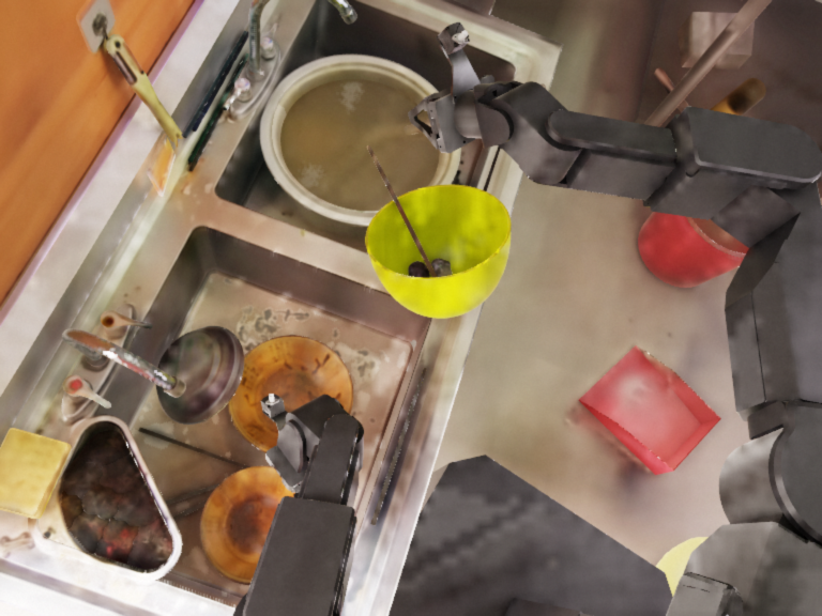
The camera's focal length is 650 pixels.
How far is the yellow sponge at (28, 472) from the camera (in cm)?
78.5
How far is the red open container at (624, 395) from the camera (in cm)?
173.5
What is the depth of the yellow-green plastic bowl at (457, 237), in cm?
95.5
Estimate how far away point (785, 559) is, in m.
0.534
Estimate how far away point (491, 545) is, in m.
1.427
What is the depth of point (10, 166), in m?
0.727
